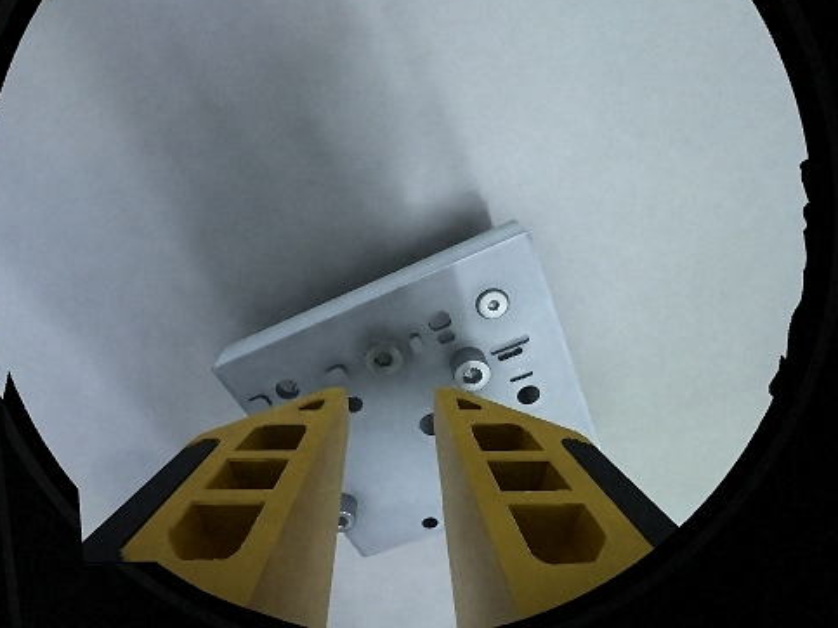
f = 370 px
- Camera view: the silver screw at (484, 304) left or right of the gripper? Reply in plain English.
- The silver screw at (484, 304) lies to the gripper's right.
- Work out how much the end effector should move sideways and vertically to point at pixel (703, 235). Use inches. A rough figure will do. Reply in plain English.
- Getting the TCP in line with pixel (703, 235) takes 5 inches right and 1 inch up.
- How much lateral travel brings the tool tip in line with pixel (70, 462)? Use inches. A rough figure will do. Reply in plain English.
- The left/right gap between the gripper fingers and pixel (70, 462) measures 7 inches left.
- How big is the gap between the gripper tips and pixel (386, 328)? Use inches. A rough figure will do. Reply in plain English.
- Pixel (386, 328) is located 1 inch from the end effector's fingertips.
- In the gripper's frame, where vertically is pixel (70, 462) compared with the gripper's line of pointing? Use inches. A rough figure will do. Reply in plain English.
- Relative to where the jaws point in the wrist view, pixel (70, 462) is 4 inches down.
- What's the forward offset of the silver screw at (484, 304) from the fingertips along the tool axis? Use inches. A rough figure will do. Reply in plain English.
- Ignoring sideways offset, the silver screw at (484, 304) is ahead of the fingertips along the tool axis by 1 inch.
